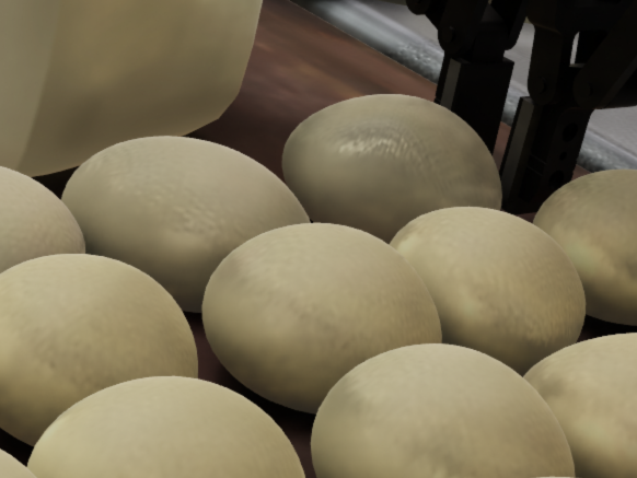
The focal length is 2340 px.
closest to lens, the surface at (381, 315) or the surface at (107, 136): the surface at (381, 315)
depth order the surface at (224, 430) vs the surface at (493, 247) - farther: the surface at (493, 247)
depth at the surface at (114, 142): 71 cm
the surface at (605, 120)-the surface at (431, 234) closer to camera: the surface at (431, 234)
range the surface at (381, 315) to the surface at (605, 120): 27 cm
